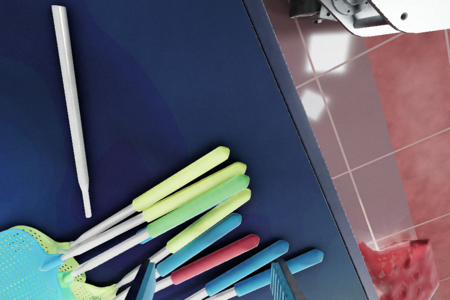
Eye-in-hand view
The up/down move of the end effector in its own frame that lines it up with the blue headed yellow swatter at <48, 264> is 4.6 centimeters down.
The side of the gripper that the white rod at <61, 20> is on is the left.
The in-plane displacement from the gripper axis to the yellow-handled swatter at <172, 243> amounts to 3.6 centimeters to the left and 3.4 centimeters down.
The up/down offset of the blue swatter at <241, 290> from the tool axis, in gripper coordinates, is 9.3 centimeters down.
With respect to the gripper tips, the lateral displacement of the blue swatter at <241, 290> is 3.2 centimeters to the right.
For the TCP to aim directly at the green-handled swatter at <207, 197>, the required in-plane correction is 0.4 centimeters to the left and 2.1 centimeters up.
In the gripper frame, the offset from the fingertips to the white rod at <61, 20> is 9.8 centimeters to the left, 14.7 centimeters up and 4.8 centimeters forward.
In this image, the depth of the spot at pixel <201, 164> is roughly 19.2 centimeters.
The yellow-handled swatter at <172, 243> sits 9.7 centimeters from the gripper's fingertips.
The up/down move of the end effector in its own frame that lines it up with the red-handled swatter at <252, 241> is 3.1 centimeters down.
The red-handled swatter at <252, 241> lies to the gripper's right.
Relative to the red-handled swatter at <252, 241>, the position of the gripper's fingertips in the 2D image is lower.
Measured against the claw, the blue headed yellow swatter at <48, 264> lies left.
